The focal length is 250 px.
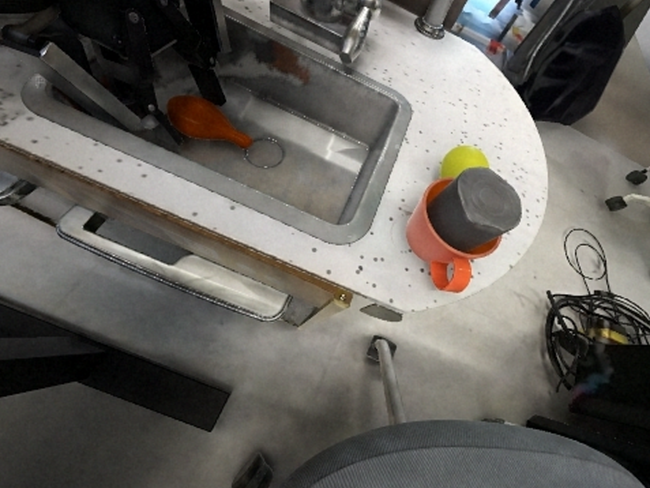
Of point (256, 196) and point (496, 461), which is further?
point (496, 461)

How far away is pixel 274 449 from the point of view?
2.017ft

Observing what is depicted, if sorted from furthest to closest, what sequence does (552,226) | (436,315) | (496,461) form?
(552,226)
(436,315)
(496,461)

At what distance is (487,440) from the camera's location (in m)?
0.236

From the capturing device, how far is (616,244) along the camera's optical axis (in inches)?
36.63

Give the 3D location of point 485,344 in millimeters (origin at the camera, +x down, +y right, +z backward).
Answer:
(295, 502, -733)

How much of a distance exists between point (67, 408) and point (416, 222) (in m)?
0.775

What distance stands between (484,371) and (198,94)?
35.78 inches

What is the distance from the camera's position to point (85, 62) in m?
0.163

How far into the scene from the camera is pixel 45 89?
0.616 feet

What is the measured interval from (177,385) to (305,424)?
0.287 meters

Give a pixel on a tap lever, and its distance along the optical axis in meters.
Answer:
(365, 2), 0.208 meters

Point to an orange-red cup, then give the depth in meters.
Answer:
[431,246], 0.154 meters

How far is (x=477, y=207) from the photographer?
0.124 metres

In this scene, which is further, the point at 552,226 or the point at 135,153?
the point at 552,226

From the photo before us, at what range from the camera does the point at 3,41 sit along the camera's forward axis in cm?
15.0

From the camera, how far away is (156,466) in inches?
23.31

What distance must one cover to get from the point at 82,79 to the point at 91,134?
0.110ft

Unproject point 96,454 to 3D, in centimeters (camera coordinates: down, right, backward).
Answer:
(38.3, -41.0, -59.1)
